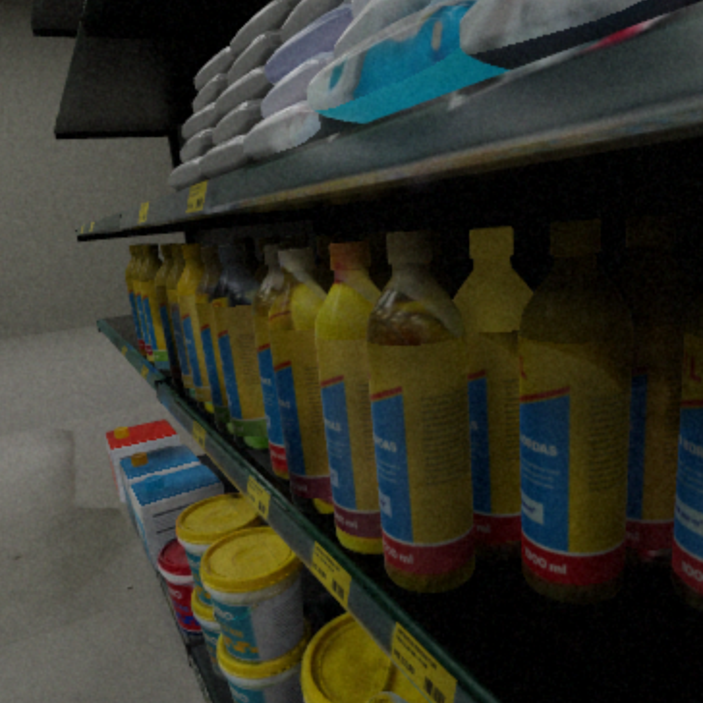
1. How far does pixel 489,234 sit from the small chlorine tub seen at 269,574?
78.9 cm.
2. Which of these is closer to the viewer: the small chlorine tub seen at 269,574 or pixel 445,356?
Pixel 445,356.
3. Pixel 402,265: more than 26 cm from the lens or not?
Yes.
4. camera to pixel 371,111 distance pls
37.1 cm.
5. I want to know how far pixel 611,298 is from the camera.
40.6 cm.
